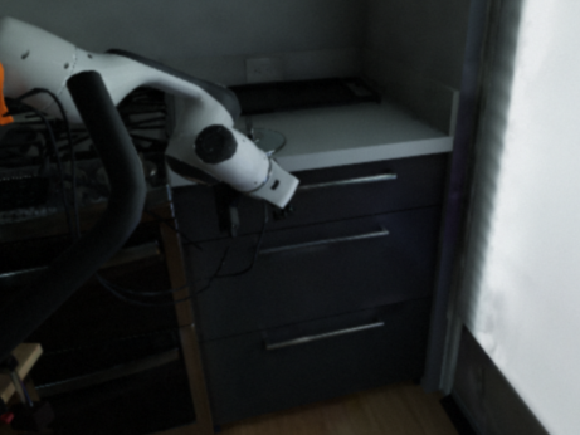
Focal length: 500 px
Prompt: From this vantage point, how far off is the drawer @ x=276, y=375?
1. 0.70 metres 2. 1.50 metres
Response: 2. 1.50 metres

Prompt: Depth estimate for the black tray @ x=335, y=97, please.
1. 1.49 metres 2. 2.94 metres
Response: 1. 1.49 metres

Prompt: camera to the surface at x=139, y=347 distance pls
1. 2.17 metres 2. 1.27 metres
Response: 2. 1.27 metres

